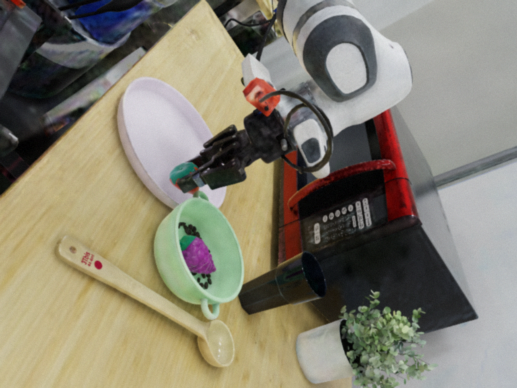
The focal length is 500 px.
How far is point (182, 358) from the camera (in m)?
0.652
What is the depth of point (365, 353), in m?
0.841
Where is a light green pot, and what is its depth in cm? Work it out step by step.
Pixel: (229, 252)
Edges: (166, 216), (235, 297)
Span in pixels = sqrt((235 - 166)**2 + (297 - 216)**2) = 106 px
Actual span ~ 15.1 cm
Depth = focal length * actual span / span in pixels = 500 * 15.1 / 106 = 71.2 cm
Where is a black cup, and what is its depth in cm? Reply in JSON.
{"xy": [261, 292], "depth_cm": 79.9}
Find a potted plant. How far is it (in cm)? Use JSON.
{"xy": [338, 348], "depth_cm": 86.4}
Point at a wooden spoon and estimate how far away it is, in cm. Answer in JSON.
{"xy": [74, 252], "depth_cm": 55.8}
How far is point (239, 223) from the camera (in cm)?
92.9
